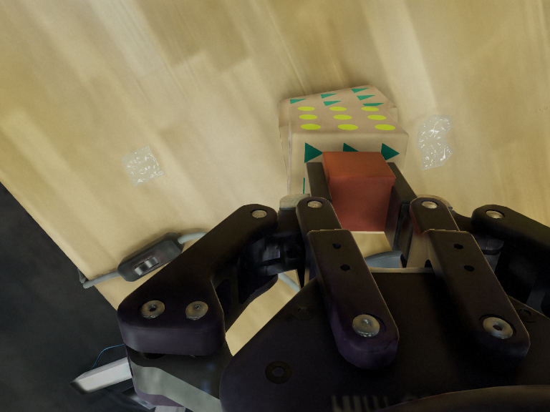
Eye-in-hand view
Kindly provide the distance between the surface at (189, 333) and the inline switch cable at (91, 282). Report lengths in cm. Number only.
Answer: 32.7
depth from camera for the inline switch cable at (91, 282)
Report lengths in cm. Number only.
Answer: 36.6
Does the camera see the surface at (384, 148) at a greater distance than the black inline switch at (157, 257)? Yes or no?
Answer: No.
What distance separates the red cube at (362, 182) from the camera? Report lengths in cm. Number only.
Answer: 14.8
does the surface at (202, 331) exceed 20 centimeters in distance from the camera
Yes or no?
Answer: No.
Taking the surface at (376, 127) as the closer one, how much farther is the surface at (69, 79)? Report lengths in cm. Number only.
Answer: 10.2
Which one is closer to the lens, the surface at (40, 281) or the surface at (51, 212), in this image?
Answer: surface at (51, 212)
